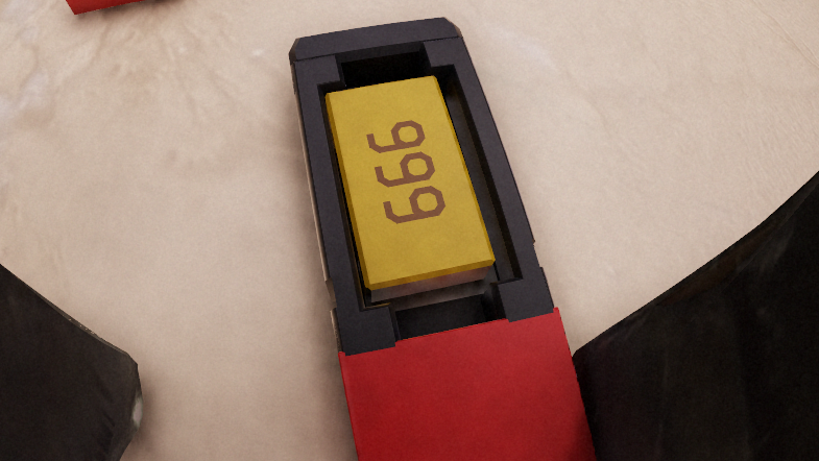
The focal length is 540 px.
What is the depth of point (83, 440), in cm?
6.8
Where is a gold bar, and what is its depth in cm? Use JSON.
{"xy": [410, 152], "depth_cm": 9.4}
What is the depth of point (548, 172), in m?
0.108
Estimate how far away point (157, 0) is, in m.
0.128
